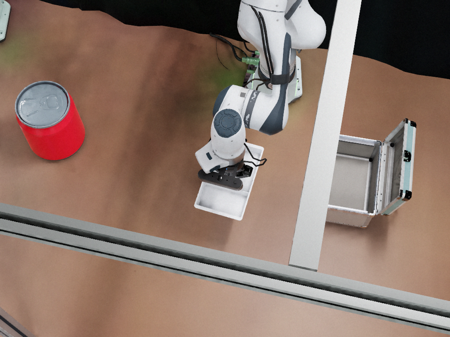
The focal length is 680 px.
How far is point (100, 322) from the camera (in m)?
1.95
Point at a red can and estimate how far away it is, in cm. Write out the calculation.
Position in the image: (35, 112)
Opposite edges: (31, 83), (68, 157)
Size in the image = √((68 - 31)² + (157 - 83)²) = 83 px
Real size ≈ 26.0 cm
Depth = focal length · real size / size in the image = 680 · 26.0 / 83 = 213.0 cm
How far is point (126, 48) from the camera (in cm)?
236.1
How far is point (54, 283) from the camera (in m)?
1.99
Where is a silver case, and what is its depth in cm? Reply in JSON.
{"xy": [361, 202], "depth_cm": 210.6}
